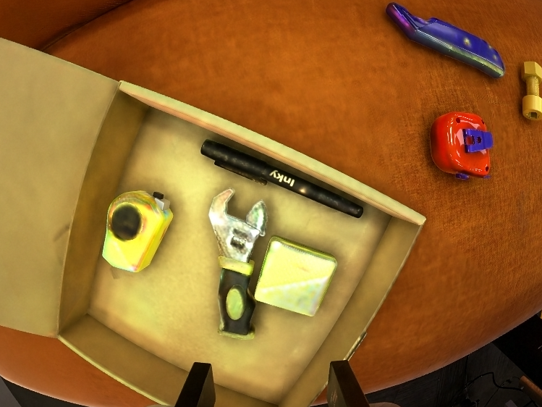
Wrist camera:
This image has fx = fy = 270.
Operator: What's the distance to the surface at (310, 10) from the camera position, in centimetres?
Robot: 20.8 centimetres.
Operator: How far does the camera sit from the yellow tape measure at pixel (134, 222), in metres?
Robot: 0.195 metres.
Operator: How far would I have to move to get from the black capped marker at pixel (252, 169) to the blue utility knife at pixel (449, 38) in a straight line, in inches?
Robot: 8.8 inches.
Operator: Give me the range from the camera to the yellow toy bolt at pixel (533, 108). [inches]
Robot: 7.1 inches.
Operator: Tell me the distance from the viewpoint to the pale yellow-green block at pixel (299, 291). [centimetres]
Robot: 20.0 centimetres.
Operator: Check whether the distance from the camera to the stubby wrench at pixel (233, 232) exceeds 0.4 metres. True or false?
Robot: False.
